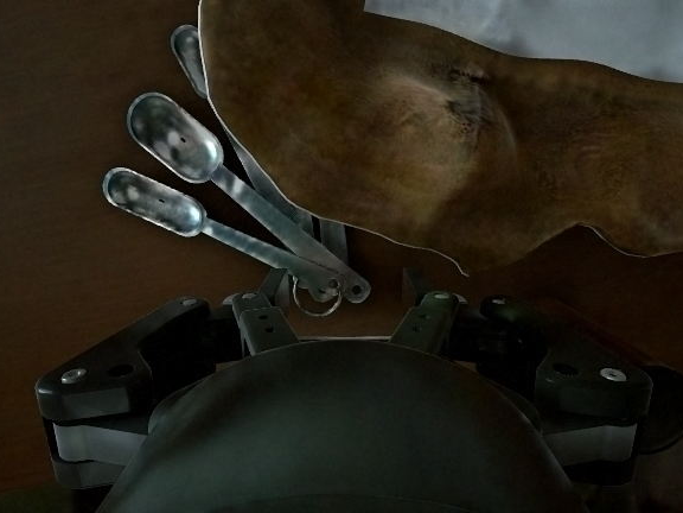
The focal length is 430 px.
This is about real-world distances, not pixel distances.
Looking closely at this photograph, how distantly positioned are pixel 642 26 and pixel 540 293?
0.391ft

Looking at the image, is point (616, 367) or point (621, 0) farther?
point (621, 0)

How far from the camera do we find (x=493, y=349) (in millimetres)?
142

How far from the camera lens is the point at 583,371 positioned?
9.9 centimetres

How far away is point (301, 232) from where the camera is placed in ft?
0.639

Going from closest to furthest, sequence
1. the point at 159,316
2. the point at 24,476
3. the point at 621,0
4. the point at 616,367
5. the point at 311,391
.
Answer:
1. the point at 311,391
2. the point at 616,367
3. the point at 159,316
4. the point at 621,0
5. the point at 24,476

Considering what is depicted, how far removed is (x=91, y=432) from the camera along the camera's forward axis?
9.7 cm

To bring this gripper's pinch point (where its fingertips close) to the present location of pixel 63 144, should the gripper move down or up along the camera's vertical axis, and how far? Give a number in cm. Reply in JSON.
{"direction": "up", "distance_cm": 6.5}

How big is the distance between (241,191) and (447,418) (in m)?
0.160

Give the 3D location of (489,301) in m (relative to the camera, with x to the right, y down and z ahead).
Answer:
(0.049, 0.015, 0.143)

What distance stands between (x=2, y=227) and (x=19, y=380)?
78 mm

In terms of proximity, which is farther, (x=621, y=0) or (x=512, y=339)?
(x=621, y=0)

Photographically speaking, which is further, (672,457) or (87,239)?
(672,457)

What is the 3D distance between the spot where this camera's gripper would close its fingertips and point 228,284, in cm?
5.8

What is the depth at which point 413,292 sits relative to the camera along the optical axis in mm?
164

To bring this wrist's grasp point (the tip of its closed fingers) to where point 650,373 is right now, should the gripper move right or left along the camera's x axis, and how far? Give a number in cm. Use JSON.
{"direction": "right", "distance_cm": 9.6}

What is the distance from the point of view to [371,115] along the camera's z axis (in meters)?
0.141

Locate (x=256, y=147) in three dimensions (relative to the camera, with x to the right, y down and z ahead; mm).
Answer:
(-30, -38, 151)

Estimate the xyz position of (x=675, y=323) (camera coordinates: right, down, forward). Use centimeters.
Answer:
(16.7, 3.3, 21.3)

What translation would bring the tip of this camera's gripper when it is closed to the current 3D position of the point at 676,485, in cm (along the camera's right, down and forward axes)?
(54.0, 35.5, 49.3)

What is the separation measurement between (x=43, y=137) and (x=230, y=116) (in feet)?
0.353

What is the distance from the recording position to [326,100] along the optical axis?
142 millimetres

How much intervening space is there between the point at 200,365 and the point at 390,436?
0.116 metres

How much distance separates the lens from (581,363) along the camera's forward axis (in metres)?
0.103

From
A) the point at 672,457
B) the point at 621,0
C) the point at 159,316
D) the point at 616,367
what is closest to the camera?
the point at 616,367

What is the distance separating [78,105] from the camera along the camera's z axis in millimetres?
193

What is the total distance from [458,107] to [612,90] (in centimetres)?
8.2
